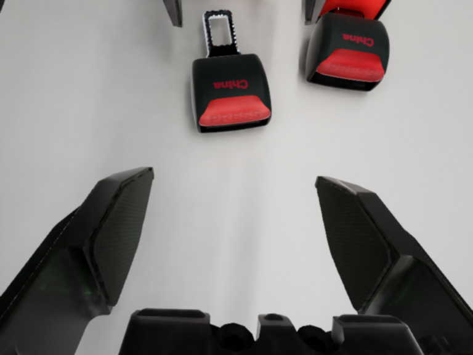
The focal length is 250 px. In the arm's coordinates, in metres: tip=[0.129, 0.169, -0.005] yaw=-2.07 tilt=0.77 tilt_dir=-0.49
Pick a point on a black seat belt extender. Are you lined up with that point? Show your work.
Black seat belt extender: pixel (220, 79)
Spot straight below the gripper: (230, 195)
Offset right in the picture ≈ -0.011 m
Offset up in the picture ≈ 0.067 m
Picture right, in the arm's axes = (cos(yaw), sin(yaw)) = (cos(-2.07), sin(-2.07)) = (-0.479, -0.878)
Picture up, in the arm's axes = (-sin(yaw), cos(yaw)) = (0.878, -0.479)
Move = offset right × picture right + offset up × picture up = -0.011 × (-0.479, -0.878) + 0.067 × (0.878, -0.479) = (0.064, -0.022) m
New position = tip + move = (0.129, 0.169) + (0.064, -0.022) = (0.193, 0.147) m
Length of the move = √(0.064² + (-0.022)²) = 0.068 m
Lined up (within 0.02 m)? 0.068 ≥ 0.02, so no
